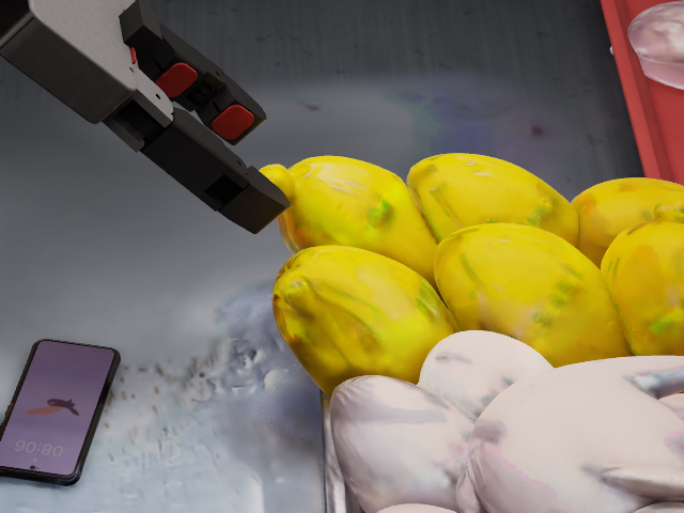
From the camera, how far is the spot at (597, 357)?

Its depth is about 5.7 ft.

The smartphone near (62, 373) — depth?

Roughly 6.1 ft from the viewpoint.

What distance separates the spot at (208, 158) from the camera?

Approximately 5.4 ft.

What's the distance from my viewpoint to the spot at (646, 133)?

6.8 ft, roughly.

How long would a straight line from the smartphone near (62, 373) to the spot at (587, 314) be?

Roughly 1.6 ft.

